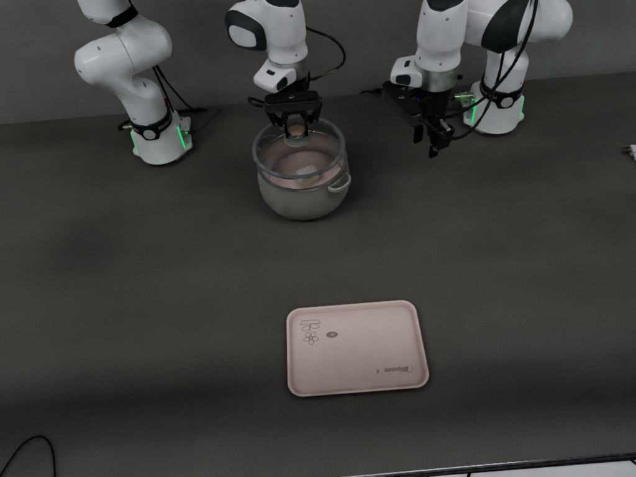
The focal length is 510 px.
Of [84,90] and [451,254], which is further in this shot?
[84,90]

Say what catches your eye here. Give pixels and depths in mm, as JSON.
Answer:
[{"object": "pink tray", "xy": [366, 340], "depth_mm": 1168}, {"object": "light green pot", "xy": [279, 202], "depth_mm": 1346}]

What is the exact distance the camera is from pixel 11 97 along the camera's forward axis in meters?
1.71

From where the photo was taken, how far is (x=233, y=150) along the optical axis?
5.302 ft

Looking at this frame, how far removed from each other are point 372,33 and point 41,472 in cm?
146.3

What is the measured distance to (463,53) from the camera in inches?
66.35

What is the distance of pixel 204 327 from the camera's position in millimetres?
1220

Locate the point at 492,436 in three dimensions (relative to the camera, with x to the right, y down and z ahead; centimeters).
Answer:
(35.0, 39.8, 102.1)

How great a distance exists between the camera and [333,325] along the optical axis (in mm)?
1196

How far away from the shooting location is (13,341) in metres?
1.23

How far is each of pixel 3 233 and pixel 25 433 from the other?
0.63m

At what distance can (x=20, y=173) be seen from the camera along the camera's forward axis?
1.61 meters

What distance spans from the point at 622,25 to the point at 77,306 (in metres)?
1.84

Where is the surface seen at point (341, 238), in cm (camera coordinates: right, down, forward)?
(6.4, -0.1, 136.5)

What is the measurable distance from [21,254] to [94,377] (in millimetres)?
479

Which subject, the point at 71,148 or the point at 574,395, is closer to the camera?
the point at 574,395

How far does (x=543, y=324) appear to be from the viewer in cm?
116.8

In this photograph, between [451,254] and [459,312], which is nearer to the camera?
[459,312]
